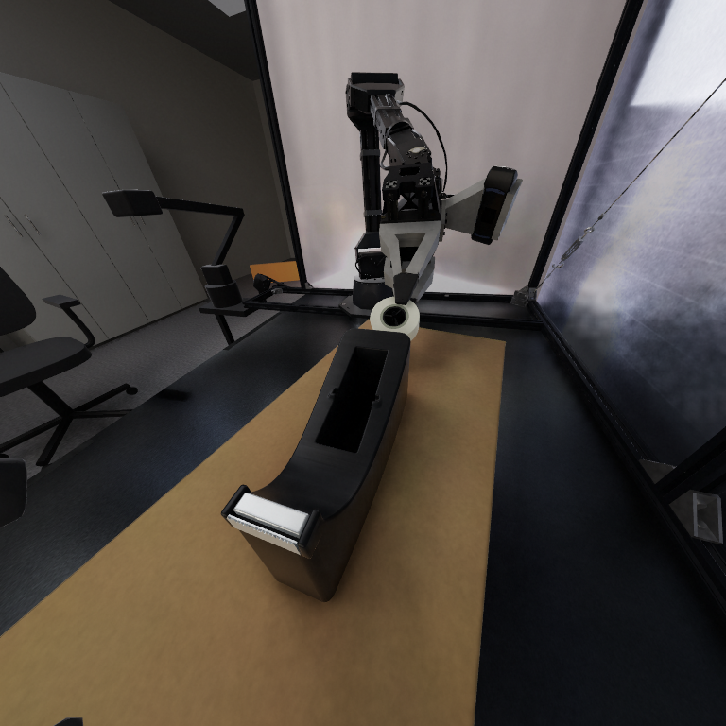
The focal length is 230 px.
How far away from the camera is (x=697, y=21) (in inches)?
12.06

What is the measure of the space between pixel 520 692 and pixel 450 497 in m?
0.151

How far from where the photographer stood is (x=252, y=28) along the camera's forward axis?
1.786 ft

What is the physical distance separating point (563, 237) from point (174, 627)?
2.863 ft

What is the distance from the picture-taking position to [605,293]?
1.346 feet

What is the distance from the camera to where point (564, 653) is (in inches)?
6.64

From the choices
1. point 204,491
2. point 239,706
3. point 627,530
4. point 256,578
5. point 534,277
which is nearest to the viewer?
point 239,706

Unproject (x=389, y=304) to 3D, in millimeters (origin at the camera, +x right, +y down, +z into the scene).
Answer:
(28, -60, 243)

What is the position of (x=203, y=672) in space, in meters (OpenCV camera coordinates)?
(-0.062, 0.121, 0.091)

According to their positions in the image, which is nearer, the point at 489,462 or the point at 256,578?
the point at 256,578

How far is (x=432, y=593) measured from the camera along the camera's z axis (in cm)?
10.6

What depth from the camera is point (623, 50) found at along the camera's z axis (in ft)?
1.387

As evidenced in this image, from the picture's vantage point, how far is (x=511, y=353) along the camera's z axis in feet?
1.590

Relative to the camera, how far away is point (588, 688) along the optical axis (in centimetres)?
15.6

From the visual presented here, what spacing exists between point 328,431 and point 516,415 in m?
0.322

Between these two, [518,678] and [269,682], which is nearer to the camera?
[269,682]
